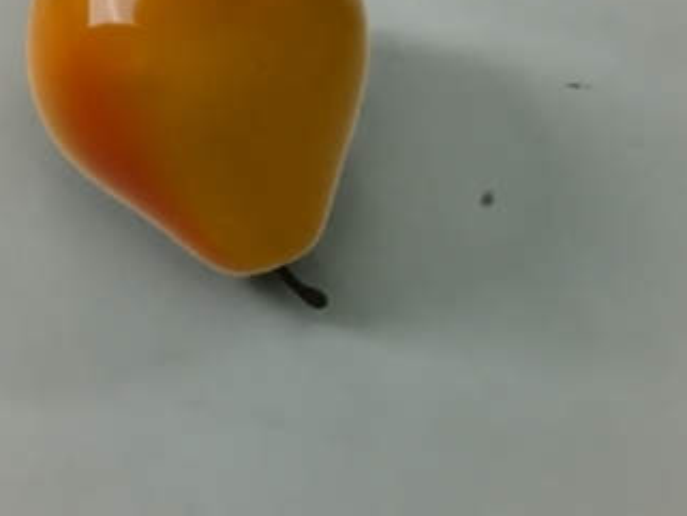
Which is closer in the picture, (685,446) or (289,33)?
(289,33)

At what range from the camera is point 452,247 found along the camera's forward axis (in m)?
0.414

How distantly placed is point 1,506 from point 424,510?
99mm

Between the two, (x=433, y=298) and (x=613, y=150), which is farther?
(x=613, y=150)

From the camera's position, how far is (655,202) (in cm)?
43.0

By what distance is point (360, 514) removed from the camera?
38.1cm

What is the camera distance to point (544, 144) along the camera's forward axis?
432mm

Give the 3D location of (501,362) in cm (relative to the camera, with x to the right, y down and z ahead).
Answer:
(4.0, 2.6, 40.3)

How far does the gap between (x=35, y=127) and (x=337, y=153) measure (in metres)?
0.085

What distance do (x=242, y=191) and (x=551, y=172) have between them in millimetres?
102

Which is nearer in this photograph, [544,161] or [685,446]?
[685,446]

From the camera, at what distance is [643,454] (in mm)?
398

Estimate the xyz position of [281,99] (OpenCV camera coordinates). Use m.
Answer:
(-0.014, -0.035, 0.355)

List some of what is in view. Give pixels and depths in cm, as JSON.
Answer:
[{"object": "orange fruit", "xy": [212, 112], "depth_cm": 35.0}]

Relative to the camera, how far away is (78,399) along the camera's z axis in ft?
1.253

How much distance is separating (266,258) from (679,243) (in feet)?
0.384

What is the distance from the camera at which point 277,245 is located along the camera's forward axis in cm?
37.8

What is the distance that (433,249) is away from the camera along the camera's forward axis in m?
0.413
